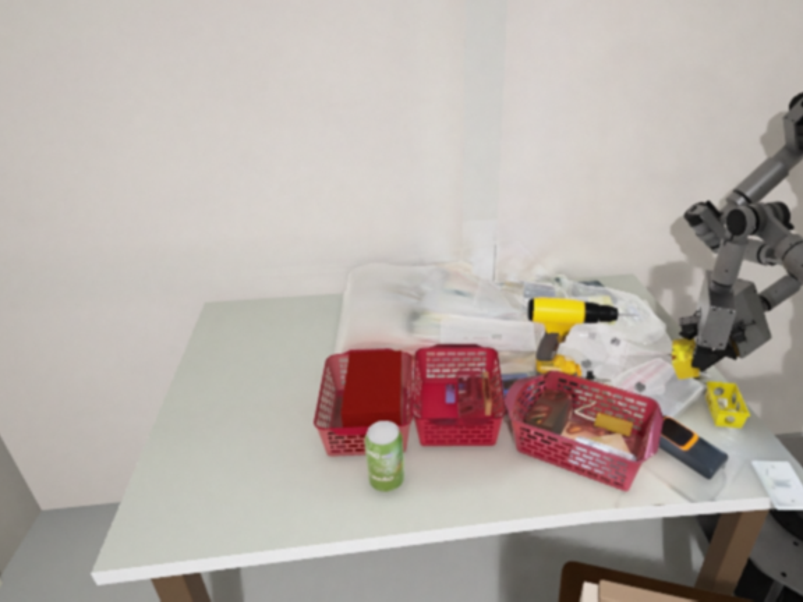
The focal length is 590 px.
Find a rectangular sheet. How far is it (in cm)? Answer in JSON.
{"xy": [453, 325], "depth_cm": 137.8}
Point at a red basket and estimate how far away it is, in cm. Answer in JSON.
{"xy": [552, 453], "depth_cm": 109.3}
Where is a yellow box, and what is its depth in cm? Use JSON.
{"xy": [685, 356], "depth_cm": 117.0}
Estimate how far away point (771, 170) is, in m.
1.443
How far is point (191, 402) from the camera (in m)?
1.260
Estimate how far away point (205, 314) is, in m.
1.552
